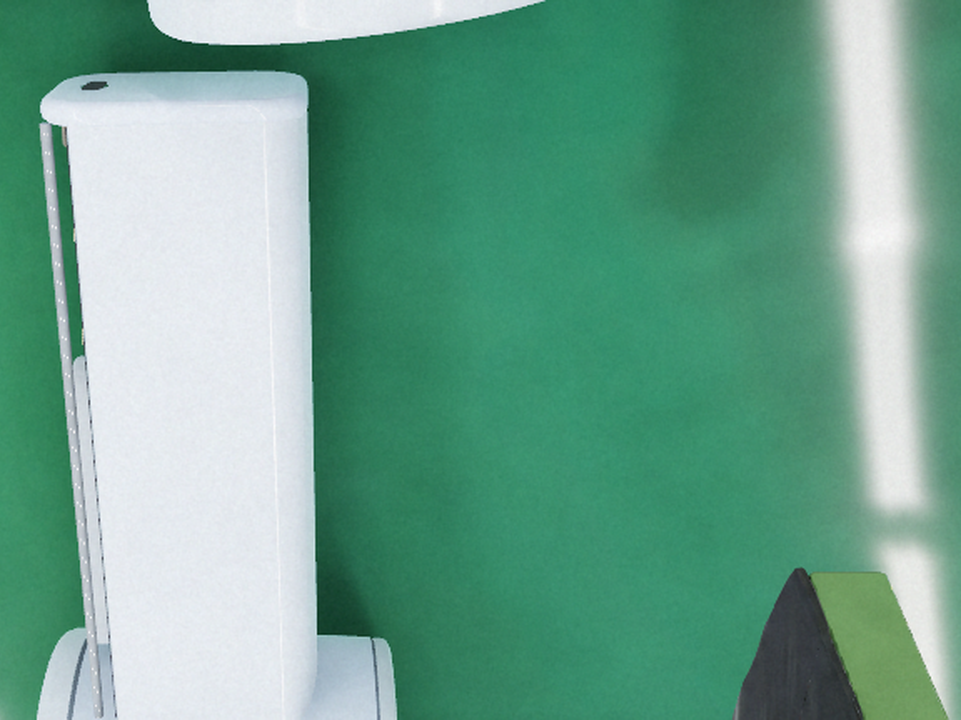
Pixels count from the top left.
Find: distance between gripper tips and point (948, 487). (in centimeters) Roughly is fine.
15
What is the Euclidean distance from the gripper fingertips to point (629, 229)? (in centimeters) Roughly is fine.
10
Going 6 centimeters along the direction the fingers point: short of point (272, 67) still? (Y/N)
Y
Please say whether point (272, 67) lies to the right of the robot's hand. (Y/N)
N
